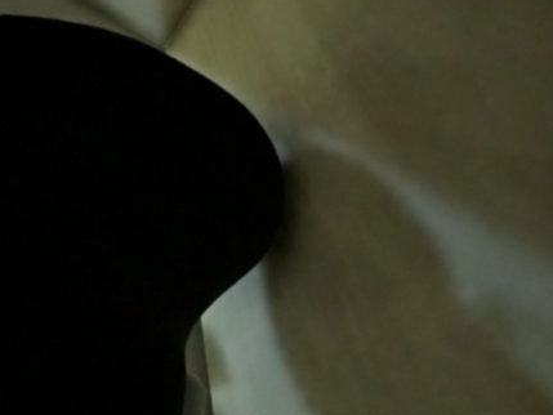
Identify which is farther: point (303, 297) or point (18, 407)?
point (303, 297)

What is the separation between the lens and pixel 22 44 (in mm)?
146

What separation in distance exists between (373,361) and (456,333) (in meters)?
0.02

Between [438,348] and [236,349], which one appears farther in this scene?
[236,349]

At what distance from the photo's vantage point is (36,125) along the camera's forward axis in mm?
126

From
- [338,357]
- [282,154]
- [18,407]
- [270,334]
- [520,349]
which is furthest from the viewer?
[282,154]

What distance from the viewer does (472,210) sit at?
118mm

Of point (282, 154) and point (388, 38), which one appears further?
point (282, 154)

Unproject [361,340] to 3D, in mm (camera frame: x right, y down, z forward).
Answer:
(17, 28, 127)

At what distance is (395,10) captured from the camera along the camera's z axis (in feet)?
0.54

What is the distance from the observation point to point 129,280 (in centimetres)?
11.0

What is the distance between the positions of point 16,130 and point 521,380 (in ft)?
0.34

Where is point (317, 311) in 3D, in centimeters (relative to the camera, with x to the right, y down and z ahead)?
(0.9, 2.4, 14.2)

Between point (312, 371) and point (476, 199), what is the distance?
0.05 metres

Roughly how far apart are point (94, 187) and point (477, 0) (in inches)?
3.66

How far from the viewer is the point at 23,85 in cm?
13.5

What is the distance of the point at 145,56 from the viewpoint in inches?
6.61

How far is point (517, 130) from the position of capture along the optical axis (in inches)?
4.62

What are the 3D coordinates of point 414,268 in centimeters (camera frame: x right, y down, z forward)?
(2.7, 1.2, 12.4)

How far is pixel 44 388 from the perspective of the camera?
2.94 inches

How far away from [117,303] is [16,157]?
0.04 m

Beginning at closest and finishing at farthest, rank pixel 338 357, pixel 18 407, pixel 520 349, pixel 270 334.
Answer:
pixel 18 407 < pixel 520 349 < pixel 338 357 < pixel 270 334
